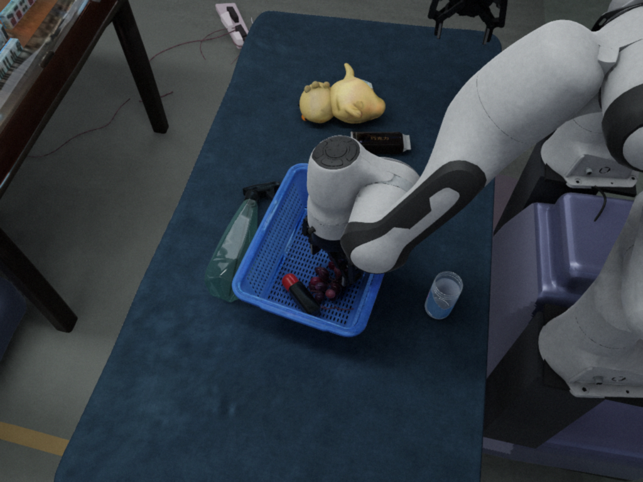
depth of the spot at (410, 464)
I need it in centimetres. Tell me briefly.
Measured from the camera, the spot at (410, 464) is 97.0 cm away.
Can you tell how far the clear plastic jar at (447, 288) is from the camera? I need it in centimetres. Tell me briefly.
The clear plastic jar at (447, 288) sits 110.5 cm from the camera.
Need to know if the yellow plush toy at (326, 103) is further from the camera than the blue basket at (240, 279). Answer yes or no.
Yes.
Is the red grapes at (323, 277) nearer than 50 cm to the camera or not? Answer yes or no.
No.
